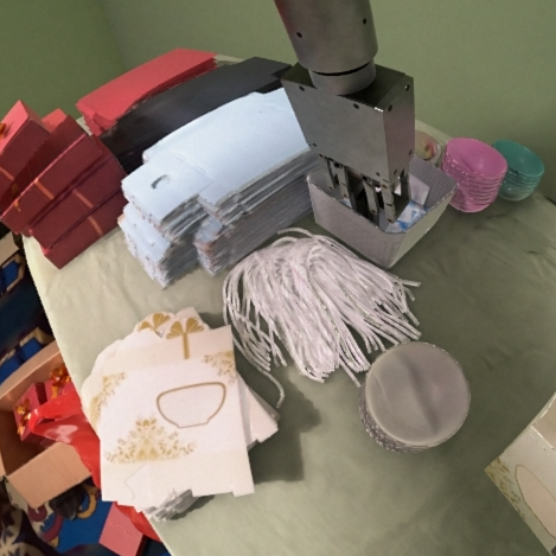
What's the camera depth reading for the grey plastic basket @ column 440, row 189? That's 38.2 cm.
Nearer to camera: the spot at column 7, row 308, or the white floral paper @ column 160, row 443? Going with the white floral paper @ column 160, row 443.
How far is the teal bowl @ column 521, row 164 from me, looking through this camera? 41.3 cm from the camera.
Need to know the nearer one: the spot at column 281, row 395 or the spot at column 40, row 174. Closer: the spot at column 281, row 395
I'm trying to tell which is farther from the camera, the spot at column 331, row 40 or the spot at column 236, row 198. The spot at column 236, row 198 is farther.
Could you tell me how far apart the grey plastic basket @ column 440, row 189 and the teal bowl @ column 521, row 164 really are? The distance is about 17.6 cm.
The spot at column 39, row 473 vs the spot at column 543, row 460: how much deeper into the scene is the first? Roughly 59.7 cm.
